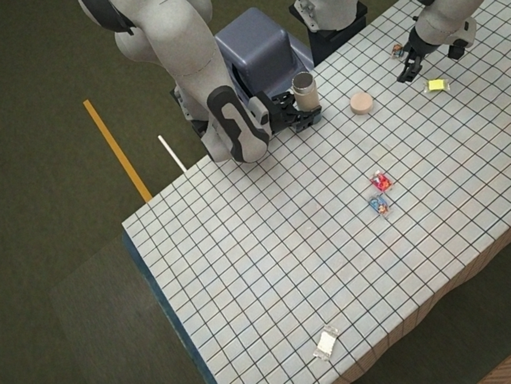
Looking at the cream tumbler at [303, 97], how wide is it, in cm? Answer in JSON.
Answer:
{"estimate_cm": 6.2}
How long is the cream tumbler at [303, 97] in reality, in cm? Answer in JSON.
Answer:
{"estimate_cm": 11.0}
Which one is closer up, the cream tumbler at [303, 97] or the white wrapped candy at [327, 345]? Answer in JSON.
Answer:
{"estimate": "white wrapped candy"}
